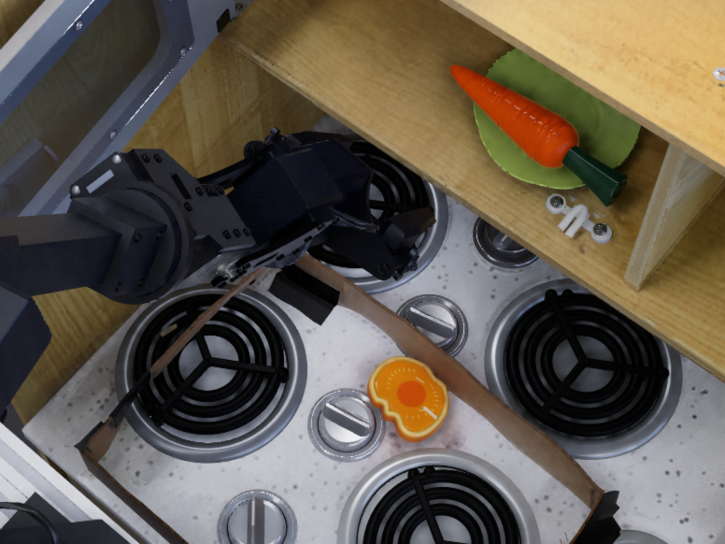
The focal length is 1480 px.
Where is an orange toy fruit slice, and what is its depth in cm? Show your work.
Location: (421, 398)
Edge pixels: (380, 364), (438, 428)
Size in pixels = √((438 - 380)² + (428 - 364)²) = 86 px
Physical size ≈ 6.1 cm
Distance = focal length × physical size / size in pixels = 1480 × 6.1 / 86 = 105.0 cm
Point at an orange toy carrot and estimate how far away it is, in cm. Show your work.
Location: (535, 135)
Edge pixels: (451, 66), (620, 193)
Size in pixels = √((620 - 451)² + (193 - 66)²) = 211 px
Physical size ≈ 12.6 cm
Distance = focal length × physical size / size in pixels = 1480 × 12.6 / 211 = 88.4 cm
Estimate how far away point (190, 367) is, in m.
1.07
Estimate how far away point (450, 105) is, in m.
0.88
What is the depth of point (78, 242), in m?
0.51
